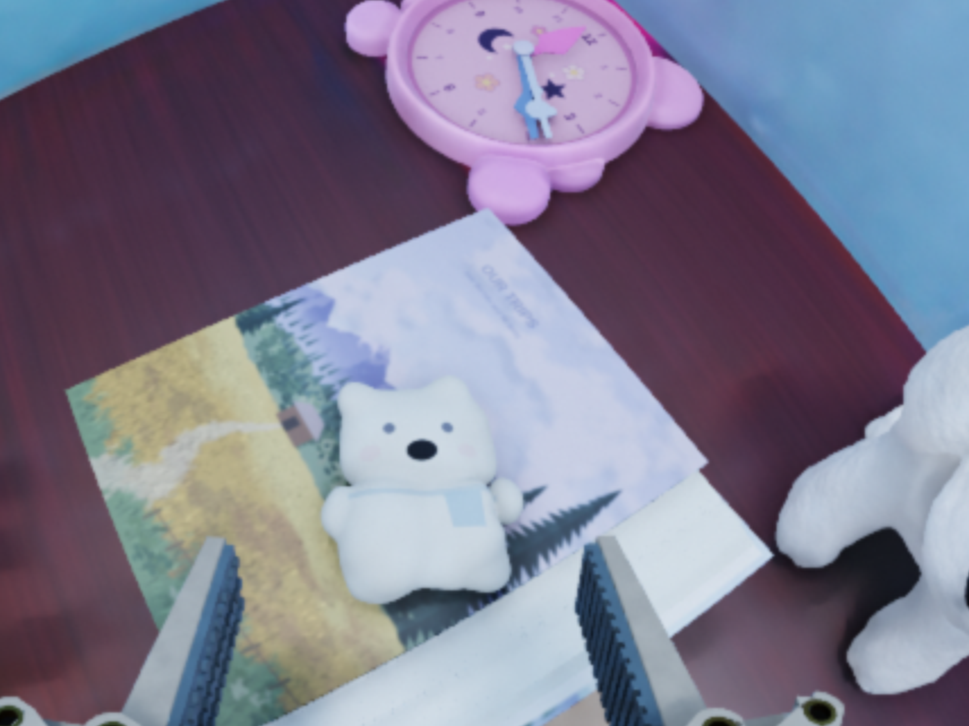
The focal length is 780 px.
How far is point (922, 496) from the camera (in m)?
0.25
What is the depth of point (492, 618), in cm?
22.6
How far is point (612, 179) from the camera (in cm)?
42.9
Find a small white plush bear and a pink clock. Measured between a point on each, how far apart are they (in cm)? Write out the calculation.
Small white plush bear: pixel (417, 471), depth ≈ 22.9 cm
Pink clock: pixel (501, 87), depth ≈ 45.0 cm
Offset across the image ≈ 19.0 cm
Depth offset = 45.0 − 22.9 = 22.1 cm
Total distance = √(offset across the image² + depth offset²) = √(19.0² + 22.1²) = 29.1 cm
